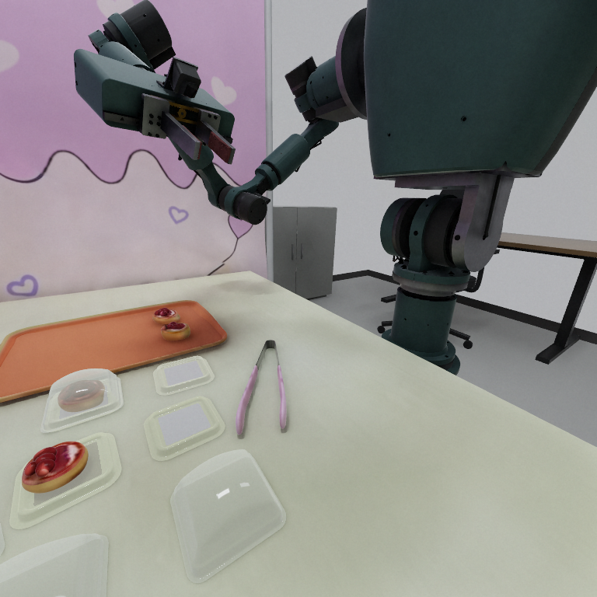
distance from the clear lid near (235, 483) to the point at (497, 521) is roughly 7.9 inches
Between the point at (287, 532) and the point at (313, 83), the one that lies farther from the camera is the point at (313, 83).
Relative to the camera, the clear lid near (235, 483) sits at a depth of 7.9 inches.
